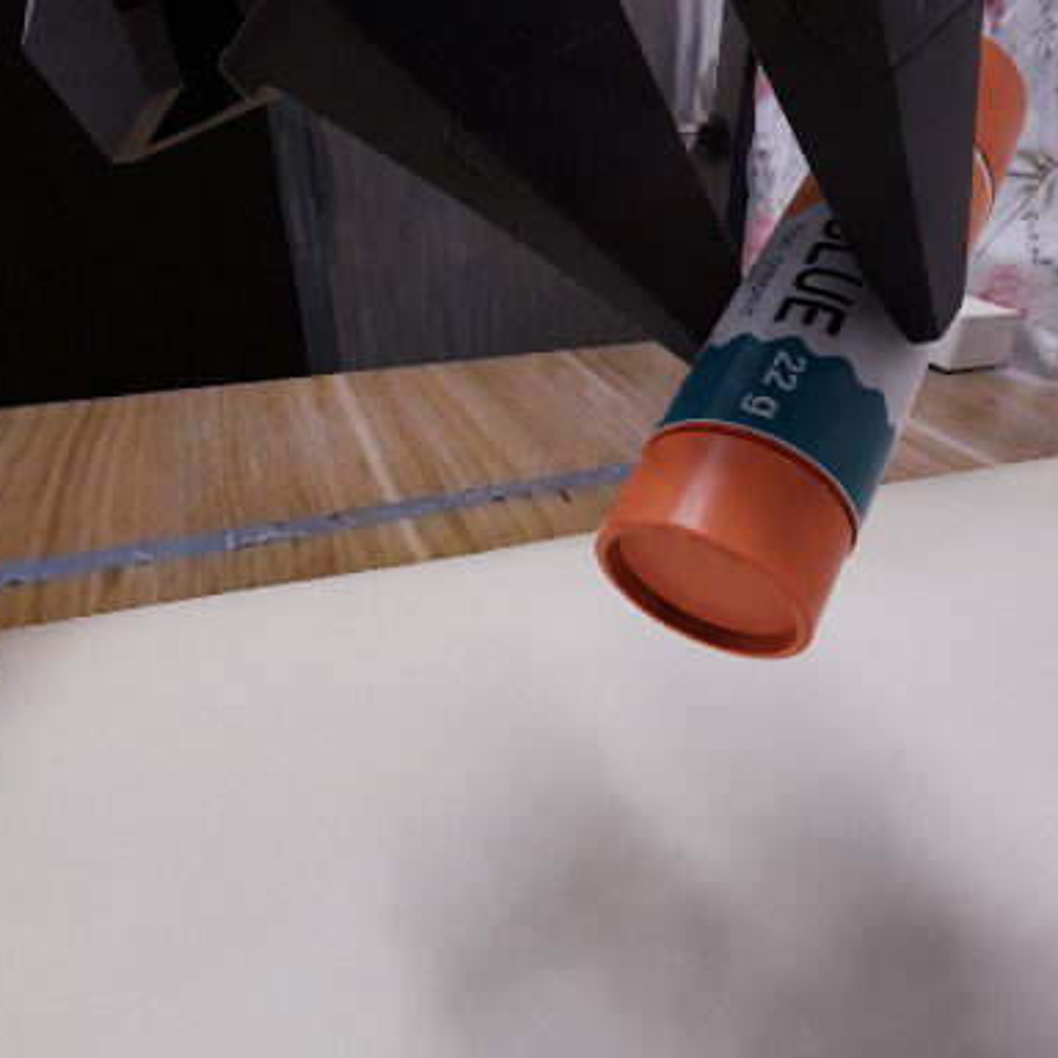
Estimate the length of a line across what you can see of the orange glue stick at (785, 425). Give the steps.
Actual size ≈ 2.6 cm
Edge pixels: (689, 373), (881, 477)
Size in the image = sqrt((881 - 689)^2 + (477 - 373)^2) = 218 px
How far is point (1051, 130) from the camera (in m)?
0.568
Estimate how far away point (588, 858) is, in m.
0.209
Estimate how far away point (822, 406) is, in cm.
8.7
